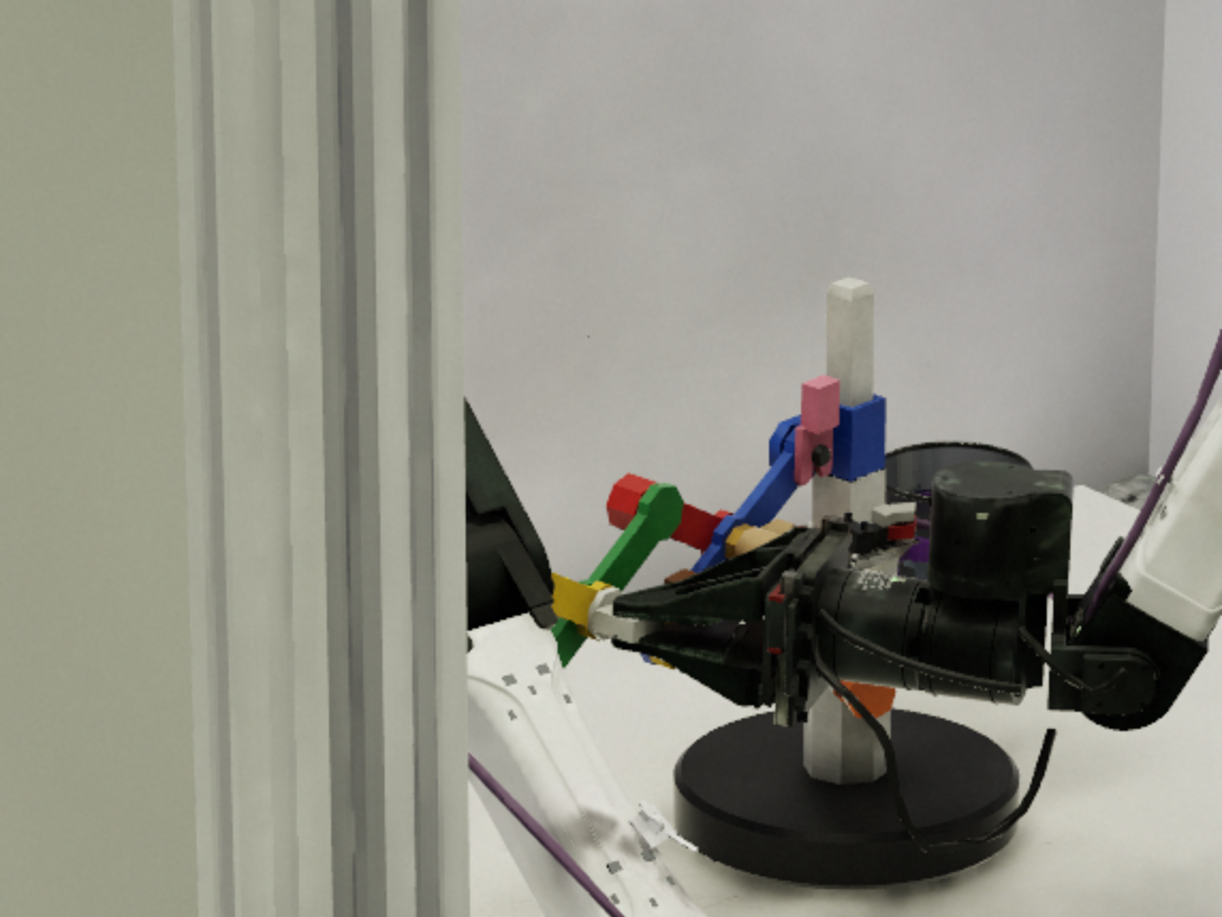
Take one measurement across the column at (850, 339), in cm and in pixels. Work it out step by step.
Physical size ~ 7.0 cm
Edge pixels: (850, 277), (850, 408)
Size in pixels = 408 - 277 = 131 px
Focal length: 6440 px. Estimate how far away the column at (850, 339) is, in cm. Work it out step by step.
Depth = focal length * physical size / size in pixels = 6440 * 7.0 / 131 = 344.1 cm
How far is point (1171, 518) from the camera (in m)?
3.242
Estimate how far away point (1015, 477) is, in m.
3.268
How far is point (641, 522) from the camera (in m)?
3.347
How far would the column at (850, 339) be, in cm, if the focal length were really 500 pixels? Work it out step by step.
Depth = focal length * physical size / size in pixels = 500 * 7.0 / 131 = 26.7 cm
